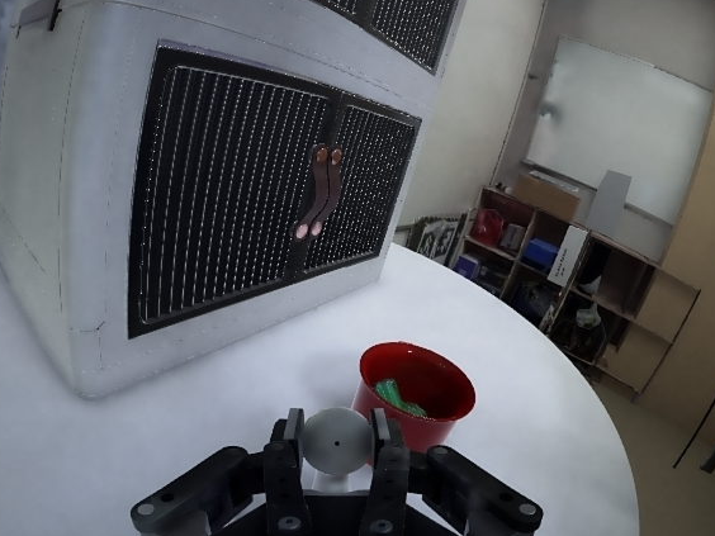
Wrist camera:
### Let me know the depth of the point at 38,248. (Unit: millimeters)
Approximately 229mm.

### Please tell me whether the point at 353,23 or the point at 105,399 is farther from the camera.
The point at 353,23.

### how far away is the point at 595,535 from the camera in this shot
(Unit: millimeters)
Approximately 243mm.

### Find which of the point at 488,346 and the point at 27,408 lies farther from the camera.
The point at 488,346.

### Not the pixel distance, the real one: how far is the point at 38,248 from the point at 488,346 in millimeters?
Approximately 520mm.

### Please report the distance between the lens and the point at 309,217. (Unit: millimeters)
Approximately 380mm.

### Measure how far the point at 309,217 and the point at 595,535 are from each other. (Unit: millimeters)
Approximately 393mm.

